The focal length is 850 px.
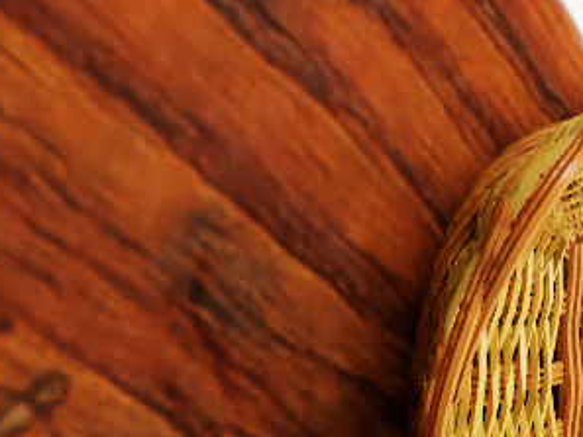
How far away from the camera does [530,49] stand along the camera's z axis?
8.02 inches

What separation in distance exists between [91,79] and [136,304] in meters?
0.045

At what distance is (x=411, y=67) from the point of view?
7.52 inches

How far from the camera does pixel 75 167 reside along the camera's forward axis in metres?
0.166

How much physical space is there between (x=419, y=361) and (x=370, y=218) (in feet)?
0.127

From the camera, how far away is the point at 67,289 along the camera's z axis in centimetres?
17.1

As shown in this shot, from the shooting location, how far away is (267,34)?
0.175 metres

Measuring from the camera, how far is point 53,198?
0.544 ft

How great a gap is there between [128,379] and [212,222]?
36 millimetres

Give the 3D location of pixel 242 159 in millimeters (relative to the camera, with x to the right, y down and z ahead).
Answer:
(-10, -12, 179)

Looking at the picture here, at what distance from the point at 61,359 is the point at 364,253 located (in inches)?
2.70

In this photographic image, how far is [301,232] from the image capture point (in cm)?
18.9

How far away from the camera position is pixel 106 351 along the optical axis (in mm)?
177

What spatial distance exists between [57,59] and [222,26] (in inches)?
1.24

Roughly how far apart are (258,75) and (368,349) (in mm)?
71

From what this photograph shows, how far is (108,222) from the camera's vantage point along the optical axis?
0.171 meters

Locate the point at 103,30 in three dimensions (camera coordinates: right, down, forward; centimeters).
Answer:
(-3.4, -3.4, 16.2)

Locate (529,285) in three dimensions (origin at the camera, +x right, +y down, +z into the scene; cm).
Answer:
(5.9, 1.7, 20.5)
